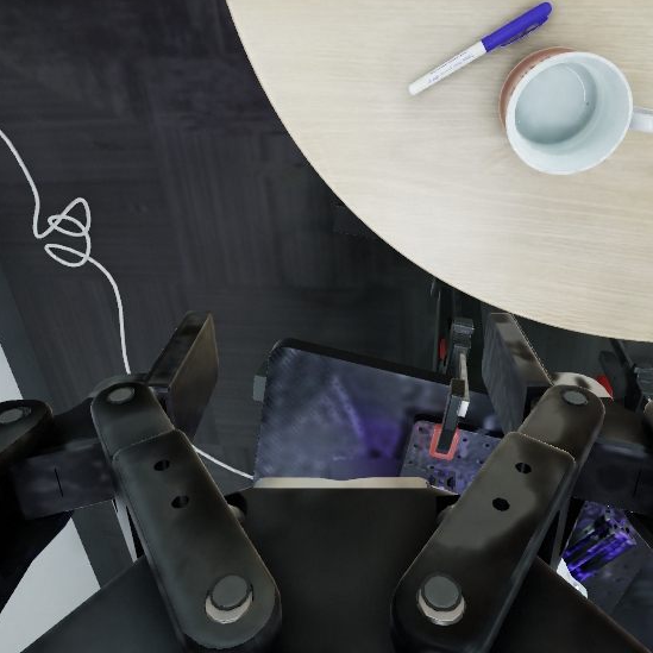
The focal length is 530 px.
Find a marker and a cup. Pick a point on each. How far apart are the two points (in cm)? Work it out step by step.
Marker: at (441, 74), depth ≈ 48.7 cm
Cup: at (557, 104), depth ≈ 48.3 cm
Gap across the image ≈ 10.9 cm
Depth gap = 48.7 - 48.3 = 0.4 cm
Total distance = √(gap across the image² + depth gap²) = √(10.9² + 0.4²) = 10.9 cm
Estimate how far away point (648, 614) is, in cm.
66.1
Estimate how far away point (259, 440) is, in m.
0.651
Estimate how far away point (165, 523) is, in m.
0.073
